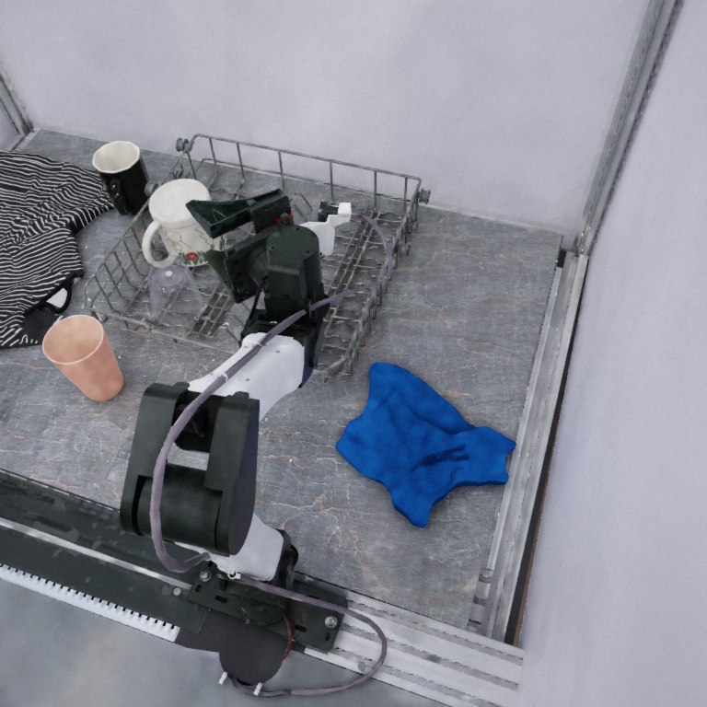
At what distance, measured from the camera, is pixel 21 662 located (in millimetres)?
867

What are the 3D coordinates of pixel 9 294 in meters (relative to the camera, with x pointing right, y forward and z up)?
(-0.594, 1.186, 0.103)

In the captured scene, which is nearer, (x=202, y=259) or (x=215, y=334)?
(x=215, y=334)

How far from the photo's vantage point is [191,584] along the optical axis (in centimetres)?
91.3

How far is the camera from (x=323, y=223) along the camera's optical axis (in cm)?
86.3

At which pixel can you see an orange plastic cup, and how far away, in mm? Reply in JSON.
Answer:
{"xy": [69, 347], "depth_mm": 1048}

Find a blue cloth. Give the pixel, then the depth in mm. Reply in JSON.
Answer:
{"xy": [448, 457], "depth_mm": 985}

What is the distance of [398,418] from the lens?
3.371 feet

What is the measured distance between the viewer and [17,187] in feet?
4.499

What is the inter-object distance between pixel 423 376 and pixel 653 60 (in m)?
0.551

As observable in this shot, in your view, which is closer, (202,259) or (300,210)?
(202,259)

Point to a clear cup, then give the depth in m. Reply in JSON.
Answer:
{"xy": [179, 293], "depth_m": 1.089}

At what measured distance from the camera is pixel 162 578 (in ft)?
3.017

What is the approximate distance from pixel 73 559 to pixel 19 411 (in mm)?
279

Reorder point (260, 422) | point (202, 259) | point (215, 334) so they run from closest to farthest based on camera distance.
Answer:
point (260, 422)
point (215, 334)
point (202, 259)

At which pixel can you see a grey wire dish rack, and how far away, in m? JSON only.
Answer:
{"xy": [182, 145], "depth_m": 1.278}

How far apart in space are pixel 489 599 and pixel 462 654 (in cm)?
10.0

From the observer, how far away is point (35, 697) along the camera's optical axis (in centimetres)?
84.3

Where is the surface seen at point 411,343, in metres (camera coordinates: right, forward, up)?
(0.094, 1.119, 0.016)

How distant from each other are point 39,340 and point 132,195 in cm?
31.5

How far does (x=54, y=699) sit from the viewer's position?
0.841 m
